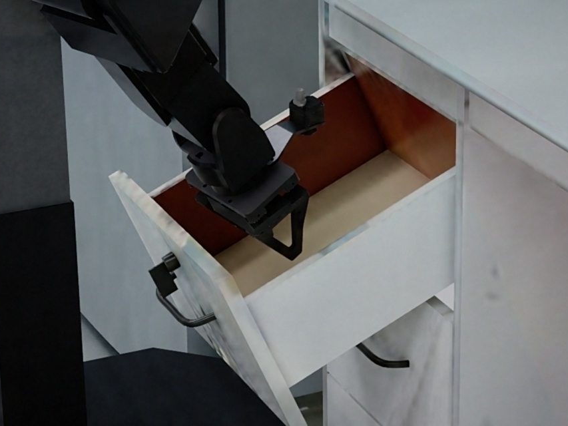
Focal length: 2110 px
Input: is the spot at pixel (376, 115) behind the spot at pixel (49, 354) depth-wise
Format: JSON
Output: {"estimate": true}
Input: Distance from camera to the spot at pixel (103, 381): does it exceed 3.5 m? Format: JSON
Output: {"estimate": false}
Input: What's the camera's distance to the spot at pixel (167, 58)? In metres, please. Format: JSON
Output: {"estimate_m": 1.72}
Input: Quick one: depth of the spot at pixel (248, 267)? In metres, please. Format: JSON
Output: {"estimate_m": 2.18}
